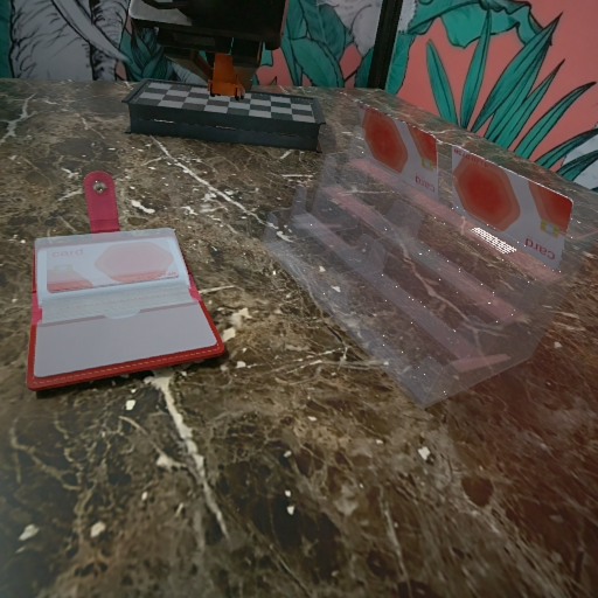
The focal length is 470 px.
Distance, the red card holder at x=67, y=333 to the checkered chess box at x=254, y=116? Use a full sentence.
A straight line from the red card holder at x=67, y=333 to the checkered chess box at x=254, y=116 would be 0.396 m long.

How far are the spot at pixel x=155, y=495 and the clear plastic rack at x=451, y=322 from each other? Use a full sentence.
Measured point to point, the spot at pixel x=155, y=495 and the clear plastic rack at x=451, y=322 are 0.197 m apart.

What's the distance to the clear plastic rack at x=451, y=322 from the camera position? Use a full sentence.
The distance between the lens and the clear plastic rack at x=451, y=322 is 0.297 m.

What's nearer the camera in this picture, the spot at pixel x=144, y=22 or the checkered chess box at x=254, y=116? Use a full sentence.
Looking at the spot at pixel x=144, y=22 and the checkered chess box at x=254, y=116, the camera sits closer to the spot at pixel x=144, y=22.

Does the spot at pixel x=315, y=115 lie farther from the camera than the spot at pixel x=222, y=338? (Y/N)
Y.

